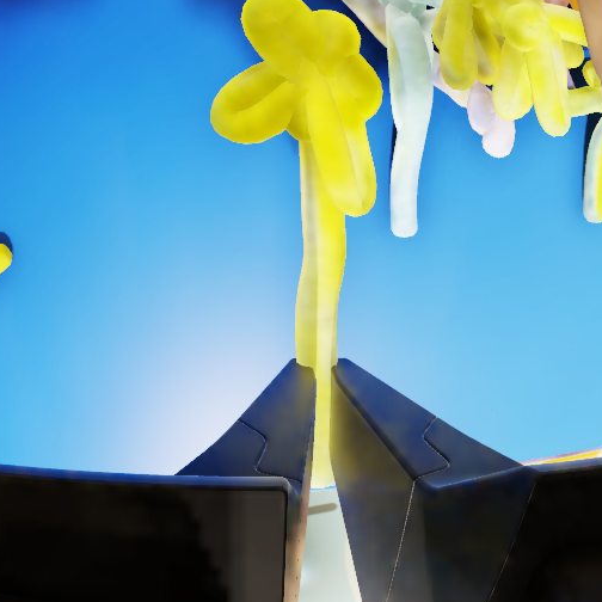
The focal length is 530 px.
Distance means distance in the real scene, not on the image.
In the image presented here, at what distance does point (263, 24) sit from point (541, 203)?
0.108 metres

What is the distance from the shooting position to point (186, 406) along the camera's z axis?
0.167m

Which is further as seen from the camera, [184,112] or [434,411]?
[434,411]

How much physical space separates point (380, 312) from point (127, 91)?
0.097 meters

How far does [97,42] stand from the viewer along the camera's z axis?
0.126 m

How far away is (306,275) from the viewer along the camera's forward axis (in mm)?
99

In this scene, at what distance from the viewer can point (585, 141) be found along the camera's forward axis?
0.143 metres

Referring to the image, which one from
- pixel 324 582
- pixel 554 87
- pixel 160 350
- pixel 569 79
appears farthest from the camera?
pixel 324 582

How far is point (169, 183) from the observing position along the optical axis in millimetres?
141

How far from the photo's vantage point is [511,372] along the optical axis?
16.9cm

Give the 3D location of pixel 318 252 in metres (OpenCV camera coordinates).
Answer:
(0.003, -0.009, 0.097)

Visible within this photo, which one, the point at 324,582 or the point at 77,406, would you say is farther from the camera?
the point at 324,582

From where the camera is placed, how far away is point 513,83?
112mm

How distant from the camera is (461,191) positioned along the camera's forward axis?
0.481ft

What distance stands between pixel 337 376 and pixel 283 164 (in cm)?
7.0

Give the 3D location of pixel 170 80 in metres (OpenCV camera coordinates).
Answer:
(-0.034, -0.060, 0.131)

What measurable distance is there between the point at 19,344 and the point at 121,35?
10.2 cm
